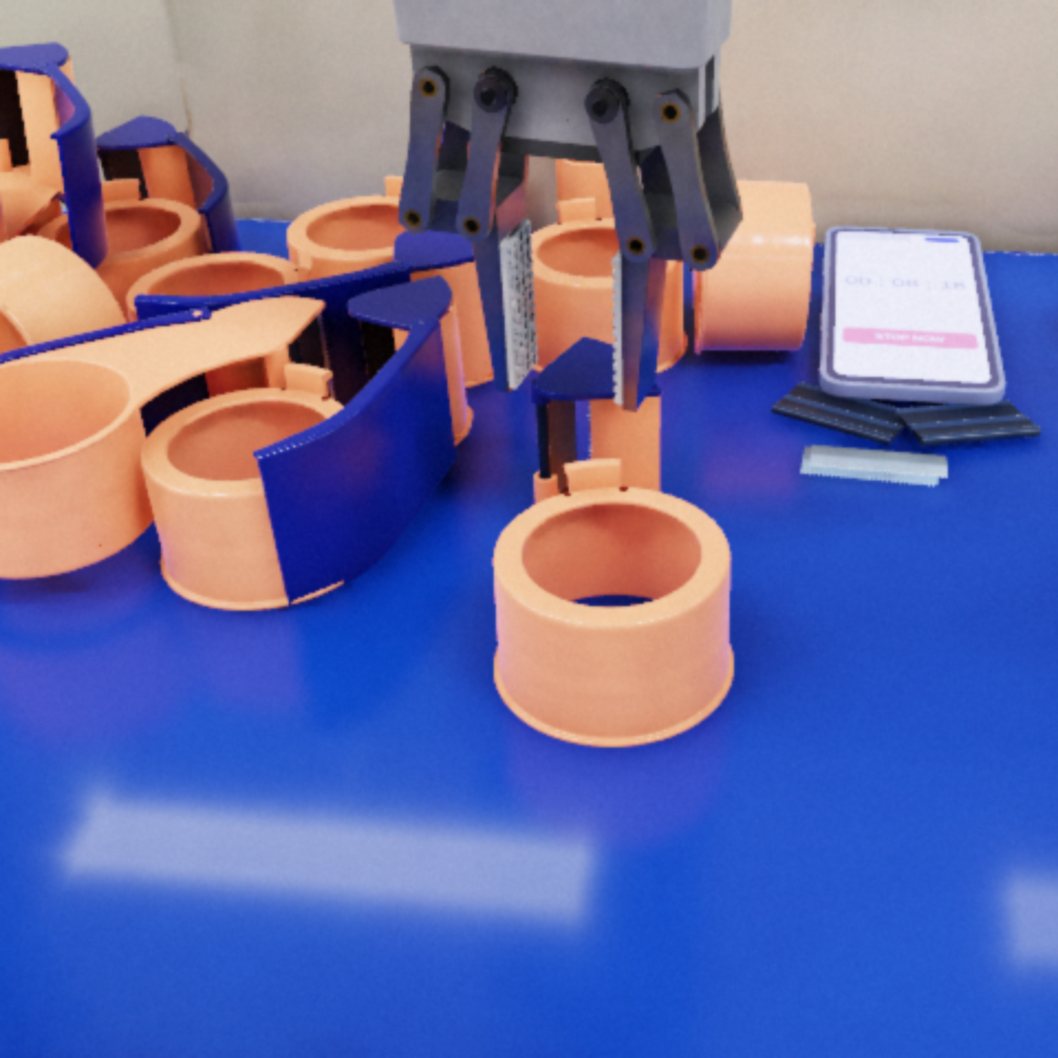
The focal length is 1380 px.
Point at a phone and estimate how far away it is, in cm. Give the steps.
Position in the image: (913, 298)
Opposite edges: (822, 312), (993, 318)
Size in the image = √((993 - 822)² + (318 - 312)²) = 171 px
Real size ≈ 8.0 cm
Distance = focal length · real size / size in the image = 1380 · 8.0 / 171 = 64.6 cm
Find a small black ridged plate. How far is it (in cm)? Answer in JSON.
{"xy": [979, 424], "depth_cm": 58.3}
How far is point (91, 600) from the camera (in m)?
0.495
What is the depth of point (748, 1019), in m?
0.353
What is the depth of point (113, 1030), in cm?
35.1
